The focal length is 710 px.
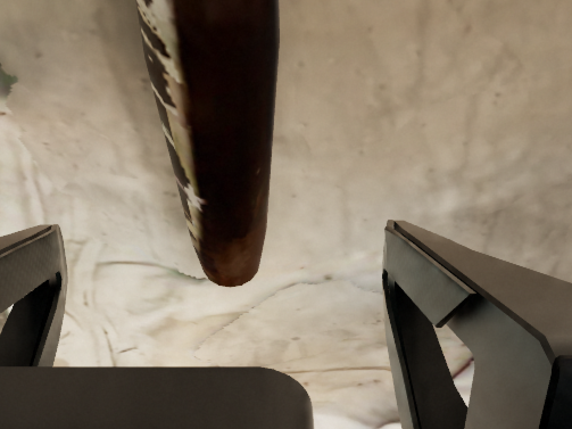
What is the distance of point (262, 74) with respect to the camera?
0.651 feet

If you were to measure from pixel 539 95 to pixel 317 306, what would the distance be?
15.3cm

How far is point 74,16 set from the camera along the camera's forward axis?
210mm

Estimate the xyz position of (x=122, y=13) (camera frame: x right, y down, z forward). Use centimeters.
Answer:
(-5.0, -6.1, 21.2)

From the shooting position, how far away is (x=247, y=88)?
0.198 metres

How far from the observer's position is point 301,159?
0.267 m

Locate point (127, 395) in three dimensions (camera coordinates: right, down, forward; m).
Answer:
(-0.015, 0.017, 0.067)

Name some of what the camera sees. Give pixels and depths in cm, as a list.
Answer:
- dark brown stick (197,76): 19.0 cm

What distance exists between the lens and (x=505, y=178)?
0.913 feet

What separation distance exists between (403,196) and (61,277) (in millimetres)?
171

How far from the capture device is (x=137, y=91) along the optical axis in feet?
0.779

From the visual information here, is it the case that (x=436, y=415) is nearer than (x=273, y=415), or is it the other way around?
(x=273, y=415)

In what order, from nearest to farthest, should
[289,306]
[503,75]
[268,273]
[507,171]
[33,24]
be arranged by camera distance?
[33,24], [503,75], [507,171], [268,273], [289,306]

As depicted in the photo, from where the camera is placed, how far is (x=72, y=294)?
0.341m

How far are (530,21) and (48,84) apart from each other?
0.505ft

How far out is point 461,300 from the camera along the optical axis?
3.70 inches

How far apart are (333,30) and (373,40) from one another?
0.014m

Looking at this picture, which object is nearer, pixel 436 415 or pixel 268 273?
pixel 436 415
